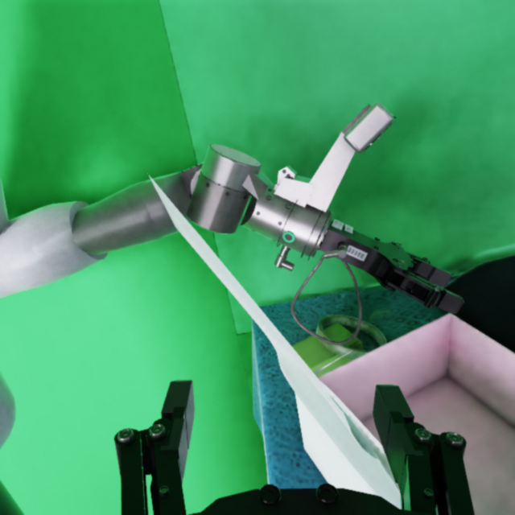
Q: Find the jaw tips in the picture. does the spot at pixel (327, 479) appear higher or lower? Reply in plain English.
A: The spot at pixel (327, 479) is lower in the picture.
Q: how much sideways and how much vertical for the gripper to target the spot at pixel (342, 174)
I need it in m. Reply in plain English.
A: 0.079 m right and 0.020 m up to line up with the spot at pixel (342, 174).
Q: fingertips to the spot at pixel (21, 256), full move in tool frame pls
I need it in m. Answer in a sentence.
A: Using the gripper's own axes, the move from the fingertips to the spot at pixel (21, 256) is 0.272 m left, 0.076 m down and 0.330 m forward.
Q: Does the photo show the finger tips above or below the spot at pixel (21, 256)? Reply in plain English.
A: The finger tips appear below the spot at pixel (21, 256) in the photo.
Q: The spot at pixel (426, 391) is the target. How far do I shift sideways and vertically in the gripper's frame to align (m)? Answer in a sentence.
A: To line the gripper up with the spot at pixel (426, 391) in its own frame, it should move 0.176 m right and 0.205 m down.
